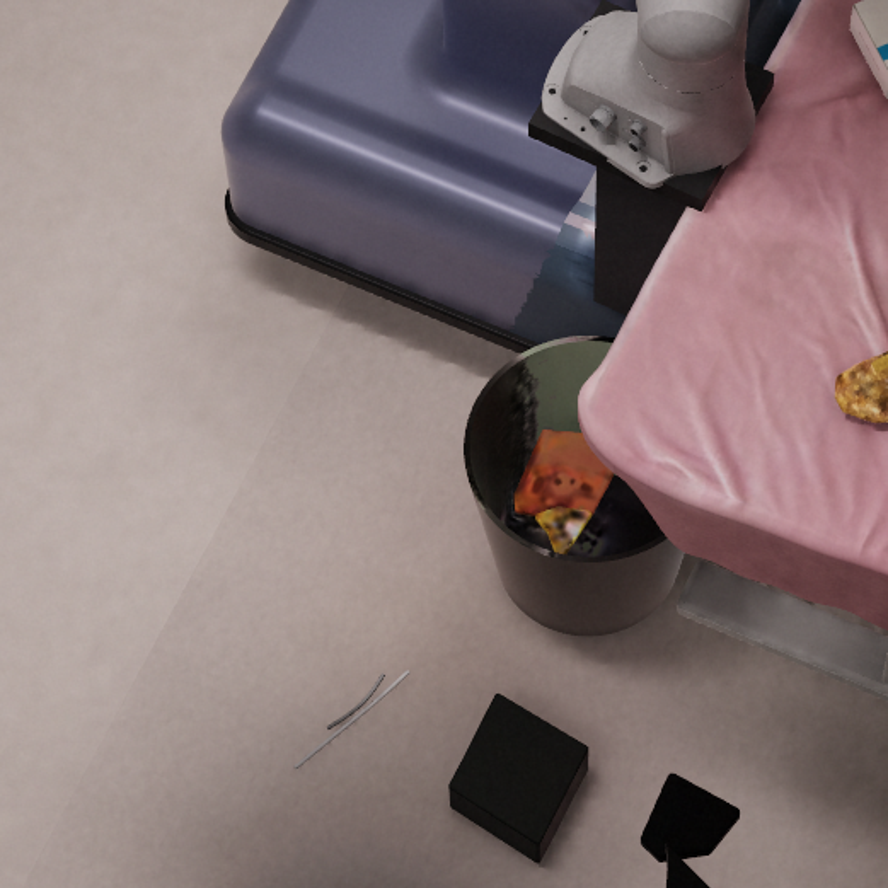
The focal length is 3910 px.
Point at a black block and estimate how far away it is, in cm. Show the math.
Location: (529, 757)
Opposite edges: (489, 833), (547, 721)
Apparent span = √((547 - 489)² + (833 - 721)²) = 126 px
Actual span ≈ 14.7 cm
Depth = focal length × actual span / apparent span = 3910 × 14.7 / 126 = 456.2 cm
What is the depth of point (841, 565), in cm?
392.4
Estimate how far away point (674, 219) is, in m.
4.15
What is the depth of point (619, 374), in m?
4.00
